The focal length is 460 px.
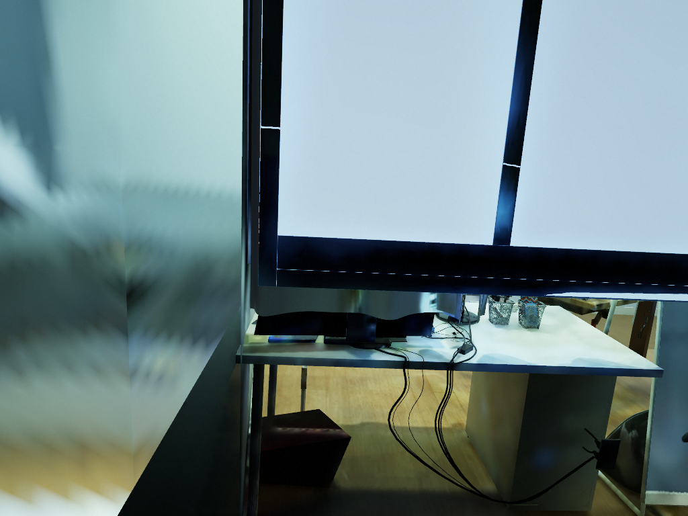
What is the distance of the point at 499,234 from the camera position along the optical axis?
1.50 m

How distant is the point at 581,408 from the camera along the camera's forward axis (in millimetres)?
1839

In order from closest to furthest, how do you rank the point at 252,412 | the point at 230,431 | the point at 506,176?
1. the point at 506,176
2. the point at 252,412
3. the point at 230,431

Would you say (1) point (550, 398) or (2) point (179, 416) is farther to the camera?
(2) point (179, 416)

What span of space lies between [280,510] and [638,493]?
159.7 cm

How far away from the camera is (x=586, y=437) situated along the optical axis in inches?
73.53

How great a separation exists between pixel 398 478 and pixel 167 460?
1.07 m

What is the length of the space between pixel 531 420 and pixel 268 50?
1.68 meters

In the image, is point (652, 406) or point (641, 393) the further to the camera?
point (641, 393)

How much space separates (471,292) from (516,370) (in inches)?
13.60

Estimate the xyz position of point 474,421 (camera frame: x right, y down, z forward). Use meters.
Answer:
(0.672, 0.846, 2.359)

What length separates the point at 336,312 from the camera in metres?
1.69

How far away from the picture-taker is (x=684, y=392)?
6.174 feet

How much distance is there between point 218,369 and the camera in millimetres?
3058

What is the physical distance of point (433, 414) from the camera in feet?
8.69

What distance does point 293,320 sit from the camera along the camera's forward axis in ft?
5.50

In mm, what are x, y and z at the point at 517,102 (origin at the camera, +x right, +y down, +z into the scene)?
(538, -484, 1420)

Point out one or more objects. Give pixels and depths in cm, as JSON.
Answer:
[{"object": "gray pen holder", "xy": [496, 321], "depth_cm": 201.4}]
